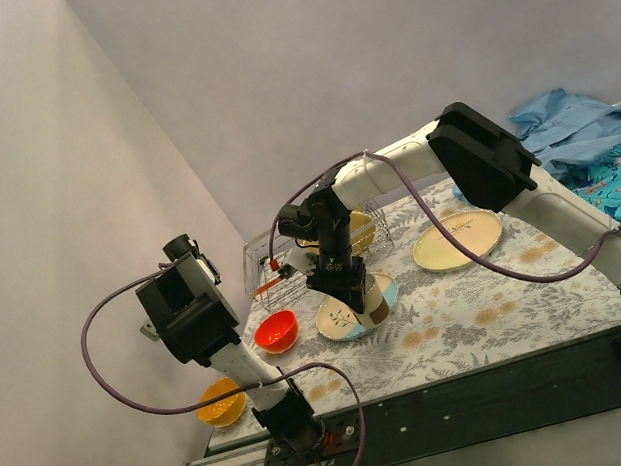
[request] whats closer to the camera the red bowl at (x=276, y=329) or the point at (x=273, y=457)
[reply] point at (x=273, y=457)
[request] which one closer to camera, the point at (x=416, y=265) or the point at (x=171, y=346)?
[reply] point at (x=171, y=346)
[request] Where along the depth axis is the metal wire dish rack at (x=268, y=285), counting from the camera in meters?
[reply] 1.212
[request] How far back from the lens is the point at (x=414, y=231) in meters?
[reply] 1.268
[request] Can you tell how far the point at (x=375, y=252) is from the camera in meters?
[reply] 1.286
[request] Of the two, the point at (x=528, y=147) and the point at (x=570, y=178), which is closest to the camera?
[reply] point at (x=570, y=178)
